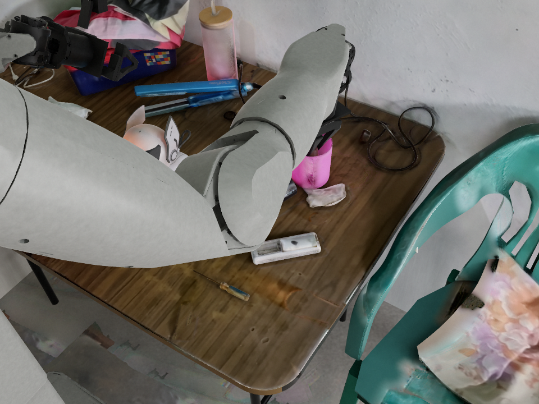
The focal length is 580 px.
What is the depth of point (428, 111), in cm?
123.1
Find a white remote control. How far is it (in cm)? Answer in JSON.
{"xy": [270, 255], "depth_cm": 103.6}
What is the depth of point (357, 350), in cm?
108.8
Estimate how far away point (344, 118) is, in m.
1.278
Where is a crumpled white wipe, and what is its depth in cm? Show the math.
Pixel: (316, 199)
Opposite edges: (306, 198), (346, 193)
Apparent span = √((346 - 306)² + (198 - 193)²) = 40 px
Real span ≈ 7.8 cm
Distance from the camera = focal length · real span / apparent span = 580 · 7.8 / 40 = 113.1 cm
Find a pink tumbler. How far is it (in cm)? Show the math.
Pixel: (217, 40)
Opposite edges: (203, 51), (235, 48)
Apparent span = √((235 - 203)² + (51 - 48)²) = 32 px
Real span ≈ 7.2 cm
Distance from the camera = focal length · real span / apparent span = 580 · 7.2 / 32 = 130.5 cm
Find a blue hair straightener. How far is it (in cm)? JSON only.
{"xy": [214, 92], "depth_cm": 134.6}
